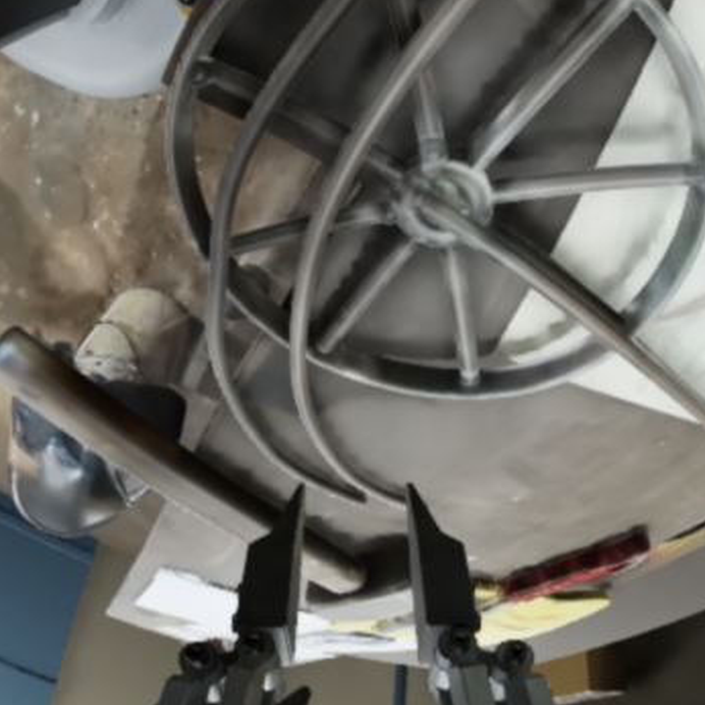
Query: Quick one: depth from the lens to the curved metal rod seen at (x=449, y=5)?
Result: About 84 mm
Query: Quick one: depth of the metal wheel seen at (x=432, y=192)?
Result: About 124 mm
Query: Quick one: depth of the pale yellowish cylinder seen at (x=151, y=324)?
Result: About 1249 mm
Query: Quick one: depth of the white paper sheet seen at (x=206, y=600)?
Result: About 449 mm
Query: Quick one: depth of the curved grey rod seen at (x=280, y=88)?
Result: About 102 mm
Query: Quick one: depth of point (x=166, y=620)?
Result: About 578 mm
